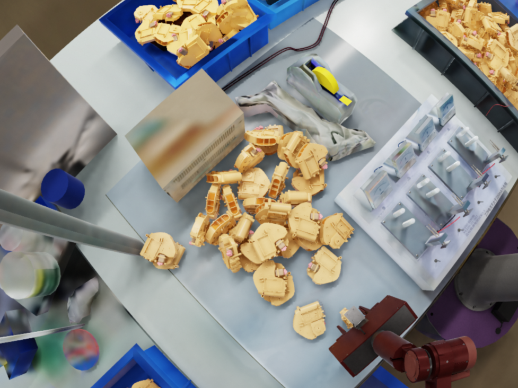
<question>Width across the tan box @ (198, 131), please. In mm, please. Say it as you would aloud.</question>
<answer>Two hundred thirty-seven millimetres</answer>
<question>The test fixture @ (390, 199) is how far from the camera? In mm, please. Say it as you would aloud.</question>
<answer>Seven hundred seventy-four millimetres</answer>
